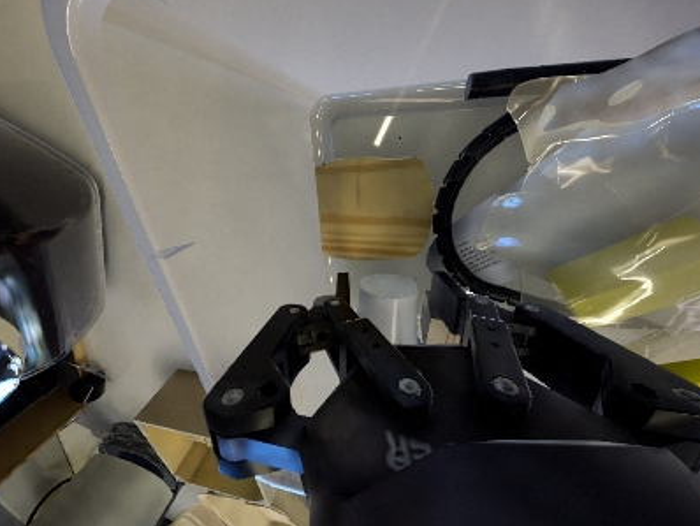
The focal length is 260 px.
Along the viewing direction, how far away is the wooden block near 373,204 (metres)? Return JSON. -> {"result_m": 0.155}
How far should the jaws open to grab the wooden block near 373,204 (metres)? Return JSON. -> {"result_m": 0.069}
